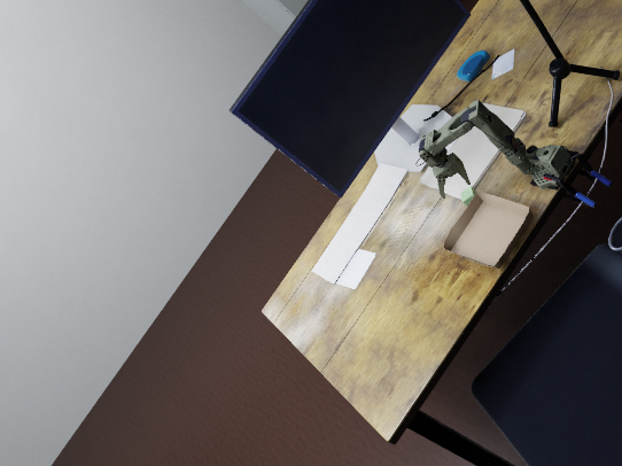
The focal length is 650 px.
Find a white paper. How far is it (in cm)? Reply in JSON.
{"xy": [349, 280], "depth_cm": 183.9}
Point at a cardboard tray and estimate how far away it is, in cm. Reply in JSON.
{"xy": [486, 241], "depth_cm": 153.8}
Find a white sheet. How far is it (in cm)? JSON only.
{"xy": [358, 226], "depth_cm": 194.5}
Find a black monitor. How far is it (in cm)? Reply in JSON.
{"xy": [364, 15], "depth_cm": 167.1}
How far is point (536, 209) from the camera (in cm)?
148.2
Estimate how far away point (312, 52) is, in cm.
163.3
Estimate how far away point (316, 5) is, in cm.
160.3
